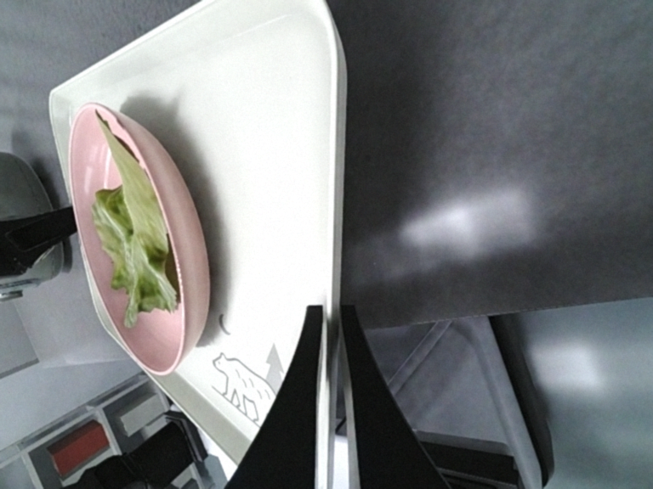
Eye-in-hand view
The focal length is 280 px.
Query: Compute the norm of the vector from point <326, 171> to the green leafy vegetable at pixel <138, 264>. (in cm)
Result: 19.5 centimeters
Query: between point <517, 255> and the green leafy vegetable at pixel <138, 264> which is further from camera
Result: the green leafy vegetable at pixel <138, 264>
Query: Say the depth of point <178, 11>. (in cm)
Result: 22.1 centimeters
